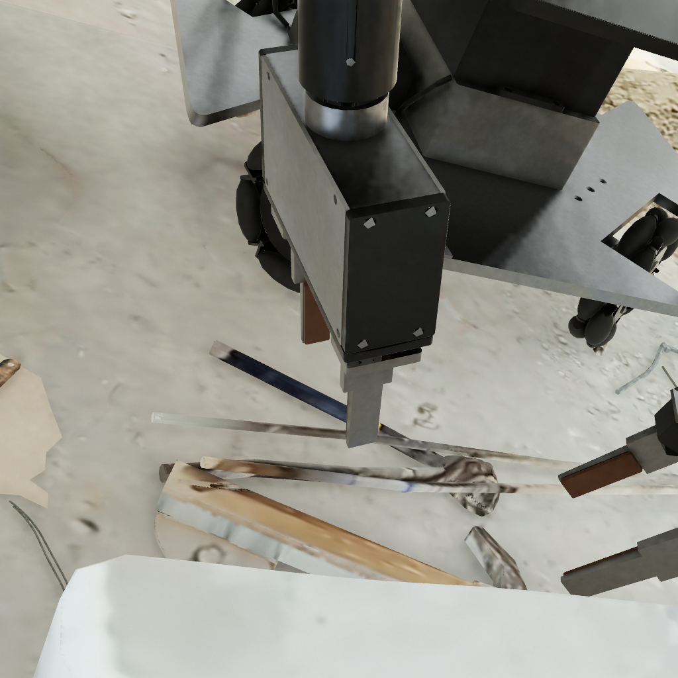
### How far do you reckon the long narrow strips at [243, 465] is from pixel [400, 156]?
Looks like 24.6 cm.

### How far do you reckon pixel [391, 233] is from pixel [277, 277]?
Looks like 42.4 cm.

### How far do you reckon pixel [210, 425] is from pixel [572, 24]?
Looks like 33.6 cm.

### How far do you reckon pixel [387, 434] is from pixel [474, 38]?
Looks like 30.9 cm.

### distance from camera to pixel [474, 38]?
The depth is 80.9 cm.

